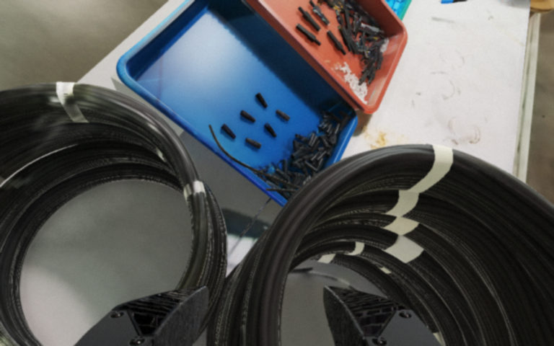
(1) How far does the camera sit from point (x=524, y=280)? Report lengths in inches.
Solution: approx. 9.3 inches
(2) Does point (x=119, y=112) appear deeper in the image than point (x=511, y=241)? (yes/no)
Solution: yes
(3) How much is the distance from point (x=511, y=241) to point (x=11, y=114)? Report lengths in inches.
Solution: approx. 17.7 inches
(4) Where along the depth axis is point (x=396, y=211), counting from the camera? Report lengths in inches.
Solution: approx. 10.4 inches
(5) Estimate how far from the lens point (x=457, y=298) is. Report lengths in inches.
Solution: approx. 12.5 inches
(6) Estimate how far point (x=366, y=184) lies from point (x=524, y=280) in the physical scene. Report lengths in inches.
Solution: approx. 5.8 inches
